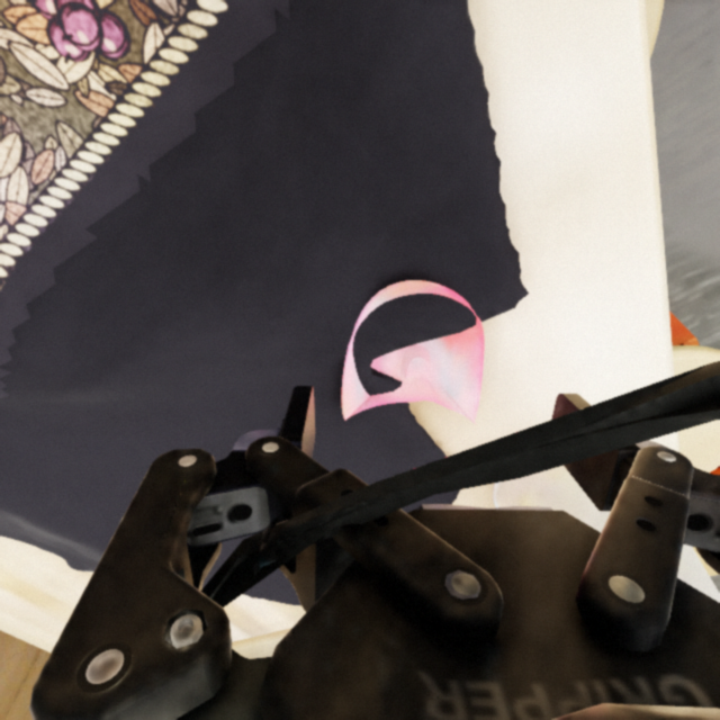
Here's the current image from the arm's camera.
Let me know the depth of point 549,521. Reply in plain English. Looks like 9.0 cm.
Let me know the depth of point 342,201. Reply in plain English. Looks like 15.9 cm.
Let me know the depth of point 476,388. Reply in plain English. Looks like 21.9 cm.
Let me know the depth of point 408,52. Reply in plain English. Looks like 13.1 cm.
Let me know the depth of point 101,17. Reply in plain English. Looks like 13.8 cm.
Let me know the depth of point 39,246. Reply in plain English. Looks like 16.9 cm.
